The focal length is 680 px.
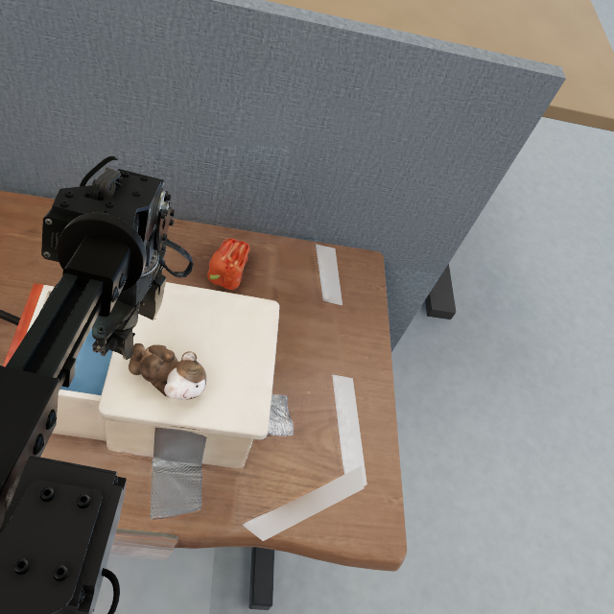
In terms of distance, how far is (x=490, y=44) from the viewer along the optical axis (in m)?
1.268

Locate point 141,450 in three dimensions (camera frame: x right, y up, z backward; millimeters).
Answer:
(-161, -139, -657)

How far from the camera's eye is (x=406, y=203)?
83.8 cm

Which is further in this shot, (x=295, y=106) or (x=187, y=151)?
(x=187, y=151)

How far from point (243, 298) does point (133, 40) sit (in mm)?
273

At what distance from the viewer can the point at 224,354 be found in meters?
0.641

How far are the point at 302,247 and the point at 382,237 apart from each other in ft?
0.347

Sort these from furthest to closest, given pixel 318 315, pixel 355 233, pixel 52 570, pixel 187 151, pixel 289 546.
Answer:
pixel 355 233 > pixel 318 315 > pixel 187 151 > pixel 289 546 > pixel 52 570

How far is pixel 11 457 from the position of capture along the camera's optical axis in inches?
9.69

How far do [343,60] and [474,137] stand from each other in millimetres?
178

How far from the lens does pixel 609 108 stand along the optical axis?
1.234 m

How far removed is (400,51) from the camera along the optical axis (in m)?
0.667

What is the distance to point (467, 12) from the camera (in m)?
1.317

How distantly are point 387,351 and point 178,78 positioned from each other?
0.387 metres

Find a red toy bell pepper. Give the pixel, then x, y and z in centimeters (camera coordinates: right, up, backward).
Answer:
(224, 263), at (-9.6, 5.1, -78.6)

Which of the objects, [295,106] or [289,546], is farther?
[295,106]

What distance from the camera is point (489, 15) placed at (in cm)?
133.0

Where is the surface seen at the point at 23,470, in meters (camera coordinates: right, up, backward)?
(-0.097, -0.056, -0.232)
